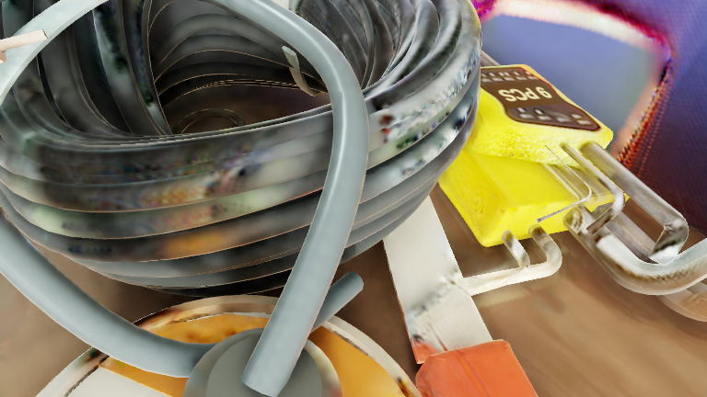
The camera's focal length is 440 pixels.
Input: Tell me the distance from the viewpoint to the grey cable at (x=307, y=281). Measure in cm.
Output: Its depth is about 4 centimetres.
Input: camera to the point at (x=439, y=319) distance pls
Measure in cm.
Output: Estimated at 9 centimetres.
Input: Is the point at (x=285, y=212) less than 10 centimetres out from the lens?
Output: yes
Input: If I'm looking through this camera, how far away is the point at (x=261, y=88), in cm?
Output: The depth is 15 centimetres.
